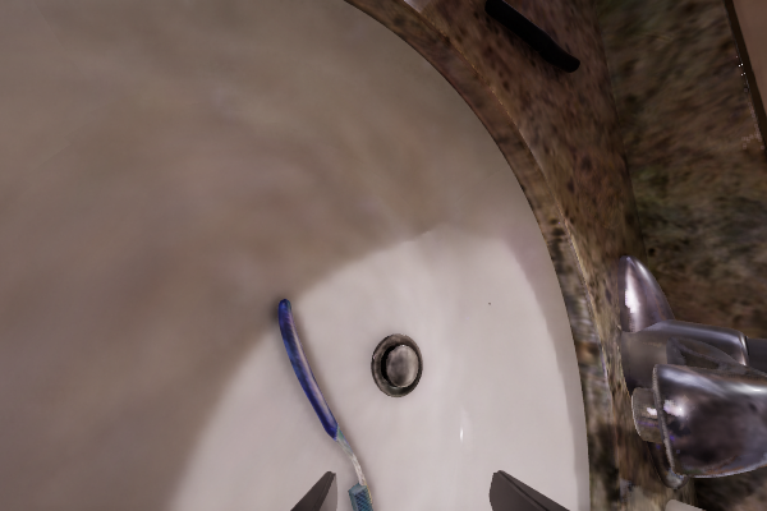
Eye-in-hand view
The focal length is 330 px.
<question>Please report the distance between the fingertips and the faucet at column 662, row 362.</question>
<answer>about 20.4 cm</answer>
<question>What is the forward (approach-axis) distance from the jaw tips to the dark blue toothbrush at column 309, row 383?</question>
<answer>about 12.0 cm</answer>
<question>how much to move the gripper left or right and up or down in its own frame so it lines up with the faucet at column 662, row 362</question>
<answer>17.0 cm to the right, 4.6 cm down</answer>
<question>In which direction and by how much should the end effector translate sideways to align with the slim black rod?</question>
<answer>7.3 cm to the right</answer>
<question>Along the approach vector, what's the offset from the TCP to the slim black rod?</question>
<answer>about 19.3 cm</answer>
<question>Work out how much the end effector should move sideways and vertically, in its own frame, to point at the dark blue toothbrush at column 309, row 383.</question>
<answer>5.9 cm to the left, 8.1 cm down</answer>
